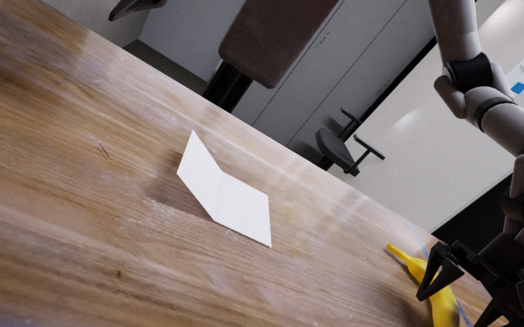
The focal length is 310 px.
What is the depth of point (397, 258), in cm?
57.3
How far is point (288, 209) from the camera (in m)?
0.467
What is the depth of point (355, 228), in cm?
56.1
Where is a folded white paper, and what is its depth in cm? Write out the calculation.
Position in the image: (206, 187)
Edge pixels: (182, 156), (270, 234)
Apparent span = sqrt((270 - 182)**2 + (234 - 156)**2) = 118 px
Physical span ~ 14.8 cm
Depth = focal length * physical span / apparent span = 310 * 14.8 / 118 = 38.9 cm
